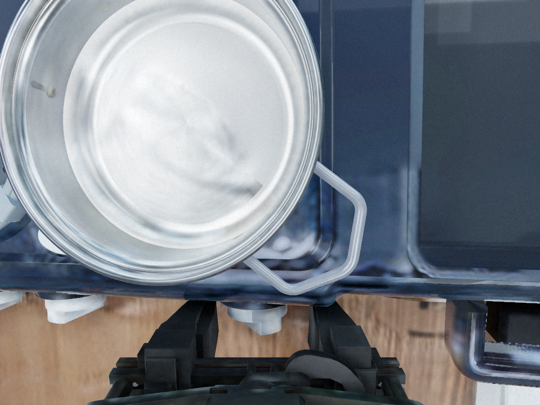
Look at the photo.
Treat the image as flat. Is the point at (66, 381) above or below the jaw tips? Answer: below
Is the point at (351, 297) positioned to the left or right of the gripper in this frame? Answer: right
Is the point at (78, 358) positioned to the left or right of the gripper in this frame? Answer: left
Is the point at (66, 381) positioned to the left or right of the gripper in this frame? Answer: left
